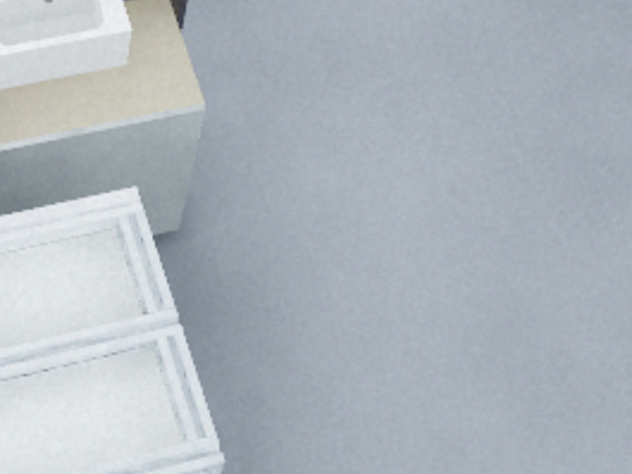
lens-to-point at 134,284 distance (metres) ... 2.53
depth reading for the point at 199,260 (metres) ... 3.12
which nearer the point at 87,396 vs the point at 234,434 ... point at 87,396
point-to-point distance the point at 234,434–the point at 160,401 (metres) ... 0.53
